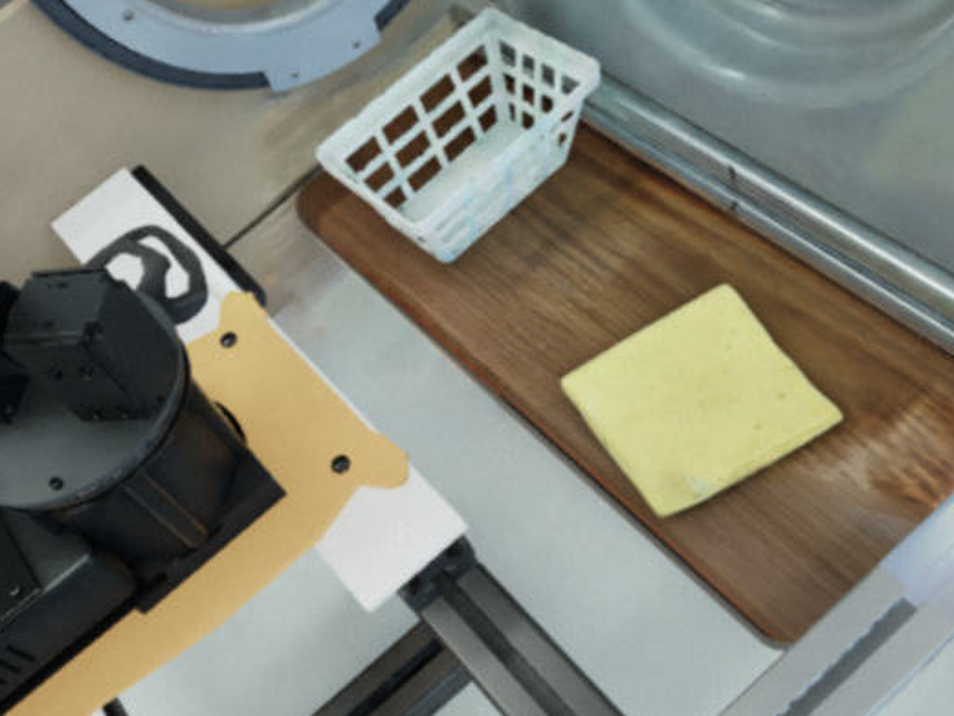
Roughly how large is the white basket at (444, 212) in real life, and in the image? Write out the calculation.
Actual size ≈ 15.2 cm
Edges: (377, 210), (566, 44)
Size in pixels = sqrt((566 - 377)^2 + (210 - 44)^2) = 252 px
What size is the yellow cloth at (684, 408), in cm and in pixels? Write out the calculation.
Actual size ≈ 10.3 cm
Edges: (611, 453), (781, 351)
Size in pixels = sqrt((781 - 611)^2 + (453 - 351)^2) = 198 px
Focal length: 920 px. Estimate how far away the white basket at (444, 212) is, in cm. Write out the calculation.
Distance from the camera = focal length * actual size / size in pixels = 920 * 15.2 / 252 = 55.5 cm
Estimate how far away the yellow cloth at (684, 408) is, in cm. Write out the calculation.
Distance from the camera = focal length * actual size / size in pixels = 920 * 10.3 / 198 = 47.9 cm
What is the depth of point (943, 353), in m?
0.46
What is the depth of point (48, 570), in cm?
35.9
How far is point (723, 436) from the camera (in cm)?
46.8
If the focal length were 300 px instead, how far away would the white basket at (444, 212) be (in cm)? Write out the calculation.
Distance from the camera = focal length * actual size / size in pixels = 300 * 15.2 / 252 = 18.1 cm
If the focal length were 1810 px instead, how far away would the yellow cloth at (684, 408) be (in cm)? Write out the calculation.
Distance from the camera = focal length * actual size / size in pixels = 1810 * 10.3 / 198 = 94.2 cm
